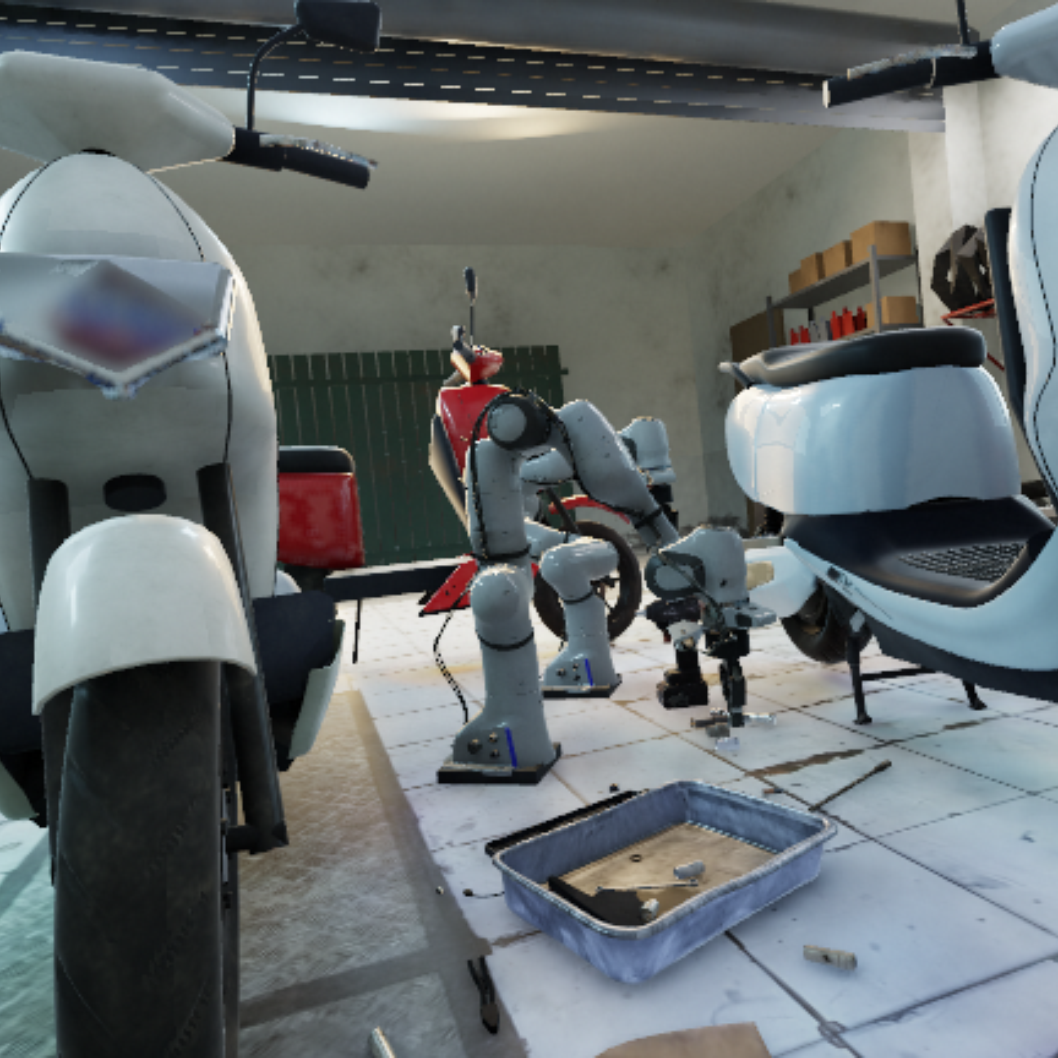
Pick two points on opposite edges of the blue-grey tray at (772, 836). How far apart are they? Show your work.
Real span ≈ 40.0 cm
Opposite edges: (539, 929), (819, 815)
Apparent span = √((819 - 539)² + (929 - 815)²) = 302 px
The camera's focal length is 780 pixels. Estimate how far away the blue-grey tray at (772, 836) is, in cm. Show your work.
Depth = focal length · real span / apparent span = 780 · 40.0 / 302 = 103.3 cm
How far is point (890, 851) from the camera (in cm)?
105.7
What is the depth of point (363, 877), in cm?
113.9
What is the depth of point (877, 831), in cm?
111.9
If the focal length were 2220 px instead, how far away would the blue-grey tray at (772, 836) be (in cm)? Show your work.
Depth = focal length · real span / apparent span = 2220 · 40.0 / 302 = 294.0 cm
